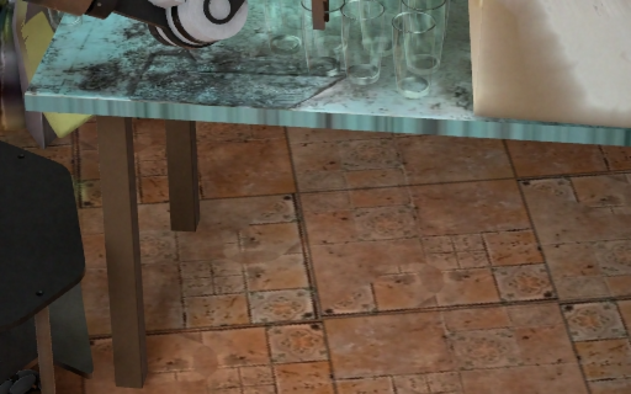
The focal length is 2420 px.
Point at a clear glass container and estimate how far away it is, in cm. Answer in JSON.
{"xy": [362, 33], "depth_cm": 329.1}
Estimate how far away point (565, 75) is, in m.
3.203
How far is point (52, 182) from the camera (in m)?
3.668
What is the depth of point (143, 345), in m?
3.733
